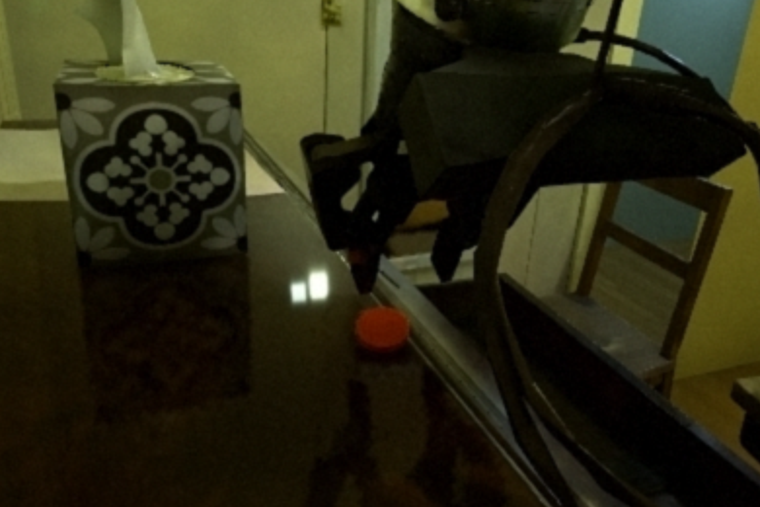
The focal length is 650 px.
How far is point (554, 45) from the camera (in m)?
0.261
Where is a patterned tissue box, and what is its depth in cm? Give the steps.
Pixel: (176, 116)
Endpoints: (139, 12), (164, 261)
Apparent size = sqrt((164 - 139)**2 + (261 - 12)**2) = 250 px
Physical size ~ 17.5 cm
Depth = focal length * physical size / apparent size = 650 * 17.5 / 250 = 45.5 cm
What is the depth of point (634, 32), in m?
1.673
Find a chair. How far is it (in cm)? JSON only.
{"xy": [651, 365], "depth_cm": 153.6}
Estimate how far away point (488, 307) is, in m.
0.192
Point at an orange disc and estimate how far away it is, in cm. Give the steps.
Pixel: (392, 326)
Endpoints: (356, 329), (409, 329)
Apparent size = 409 - 356 = 53 px
Physical size ~ 3.1 cm
Depth = focal length * physical size / apparent size = 650 * 3.1 / 53 = 38.0 cm
